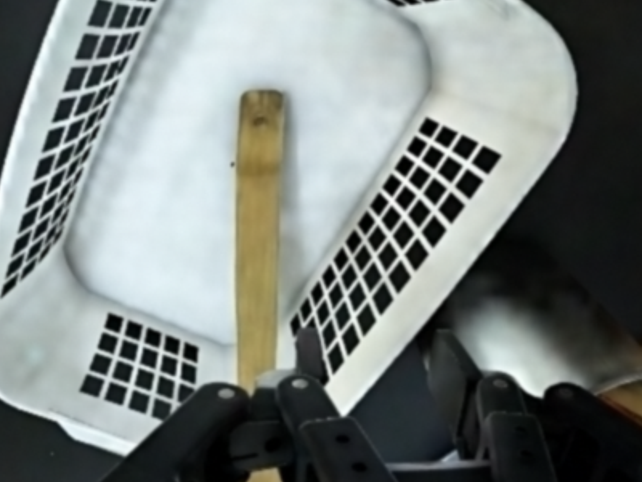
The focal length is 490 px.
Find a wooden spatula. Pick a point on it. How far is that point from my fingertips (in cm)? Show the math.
Where the fingertips would meet: at (372, 354), depth ≈ 16.9 cm
Wooden spatula: at (259, 290), depth ≈ 25.8 cm
Forward = object depth - fingertip depth = 25.8 - 16.9 = 8.9 cm
Right of the fingertips ≈ -4.4 cm
Down from the fingertips ≈ -2.0 cm
Total distance = √(forward² + right² + down²) = √(8.9² + (-4.4)² + (-2.0)²) = 10.1 cm
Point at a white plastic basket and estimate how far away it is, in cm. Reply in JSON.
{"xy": [151, 148], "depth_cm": 27.9}
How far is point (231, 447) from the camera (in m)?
0.113
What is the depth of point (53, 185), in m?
0.288
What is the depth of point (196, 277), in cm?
32.6
